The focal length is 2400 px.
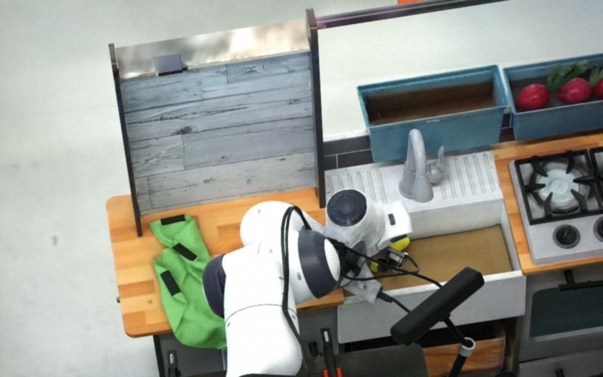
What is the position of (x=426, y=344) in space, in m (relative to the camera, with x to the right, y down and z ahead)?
(0.242, 0.302, 4.637)

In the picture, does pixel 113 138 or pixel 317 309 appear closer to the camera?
pixel 317 309

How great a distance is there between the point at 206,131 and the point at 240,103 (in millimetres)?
93

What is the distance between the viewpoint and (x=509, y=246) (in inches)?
173.54

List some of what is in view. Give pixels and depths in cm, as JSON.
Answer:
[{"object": "grey tap faucet", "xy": [423, 187], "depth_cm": 421.2}, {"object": "tap lever", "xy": [436, 173], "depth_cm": 434.9}, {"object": "toy radish", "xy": [533, 93], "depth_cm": 430.8}, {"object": "blue planter box", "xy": [447, 116], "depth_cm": 428.5}]

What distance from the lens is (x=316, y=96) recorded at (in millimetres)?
4113

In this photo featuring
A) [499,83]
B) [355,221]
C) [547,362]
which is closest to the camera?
[355,221]

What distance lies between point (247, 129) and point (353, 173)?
0.935ft

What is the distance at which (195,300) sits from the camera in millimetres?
4280

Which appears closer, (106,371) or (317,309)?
(317,309)

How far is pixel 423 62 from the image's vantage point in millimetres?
5250

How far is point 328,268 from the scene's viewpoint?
12.144ft

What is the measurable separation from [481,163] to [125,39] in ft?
3.846

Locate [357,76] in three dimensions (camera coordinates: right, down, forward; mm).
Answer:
(123, -245, 5235)

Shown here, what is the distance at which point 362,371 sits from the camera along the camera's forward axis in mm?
4030

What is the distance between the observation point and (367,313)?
4.334 metres

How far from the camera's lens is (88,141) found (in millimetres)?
5163

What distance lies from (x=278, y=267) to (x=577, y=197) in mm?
888
